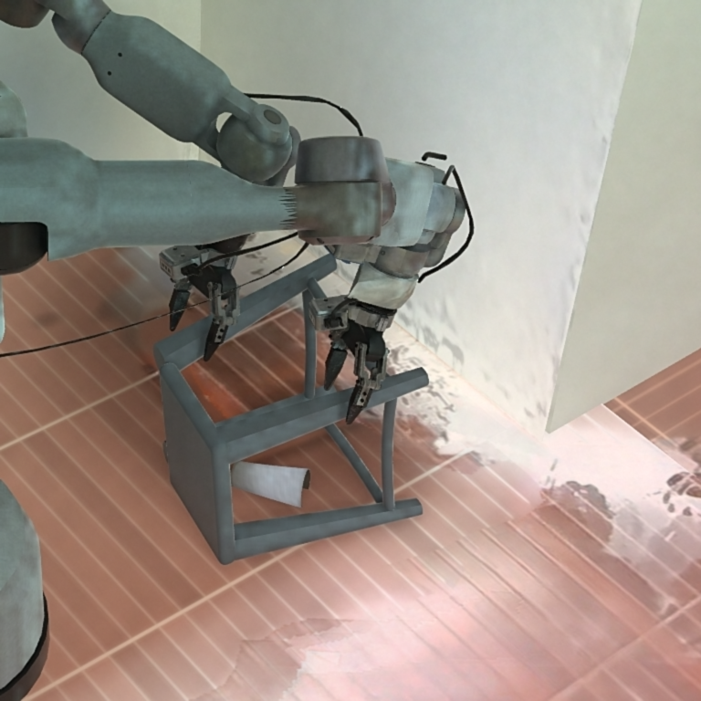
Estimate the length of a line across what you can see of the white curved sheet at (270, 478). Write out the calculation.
Real span ≈ 11.4 cm
Opposite edges: (232, 467), (307, 489)
Apparent span = sqrt((307 - 232)^2 + (489 - 467)^2) = 78 px
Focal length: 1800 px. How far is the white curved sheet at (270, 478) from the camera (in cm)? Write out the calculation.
Distance from the camera = focal length * real span / apparent span = 1800 * 11.4 / 78 = 263.1 cm
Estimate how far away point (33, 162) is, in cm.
176.6
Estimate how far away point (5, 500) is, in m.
2.168
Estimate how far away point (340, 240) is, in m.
1.855
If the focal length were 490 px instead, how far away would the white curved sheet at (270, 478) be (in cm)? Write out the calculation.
Distance from the camera = focal length * real span / apparent span = 490 * 11.4 / 78 = 71.6 cm
